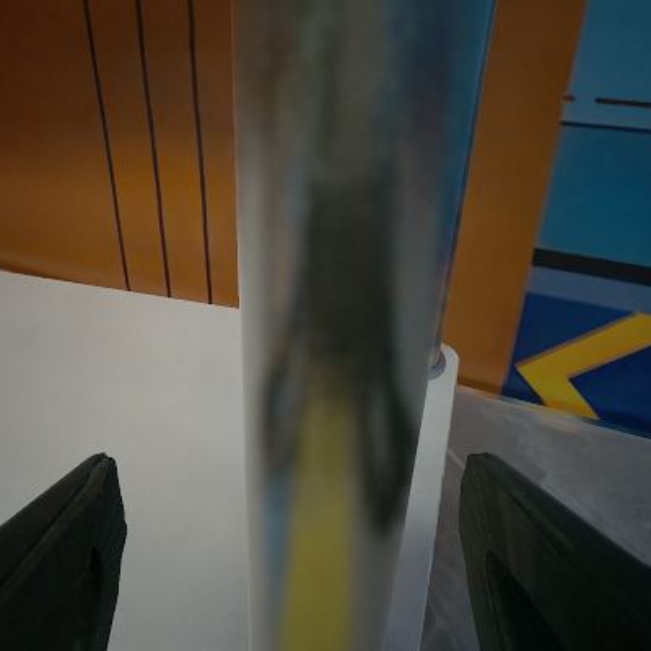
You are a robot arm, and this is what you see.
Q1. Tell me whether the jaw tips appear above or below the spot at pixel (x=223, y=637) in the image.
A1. Above.

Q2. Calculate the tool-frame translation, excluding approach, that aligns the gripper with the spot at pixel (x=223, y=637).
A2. 16 mm left, 77 mm down.

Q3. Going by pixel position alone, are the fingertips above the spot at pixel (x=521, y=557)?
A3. Yes.

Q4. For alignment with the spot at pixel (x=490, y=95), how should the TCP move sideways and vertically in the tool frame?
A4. 101 mm right, 20 mm up.

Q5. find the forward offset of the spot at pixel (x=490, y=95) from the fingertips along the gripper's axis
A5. About 247 mm.

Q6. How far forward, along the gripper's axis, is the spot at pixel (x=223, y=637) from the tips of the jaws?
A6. About 27 mm.

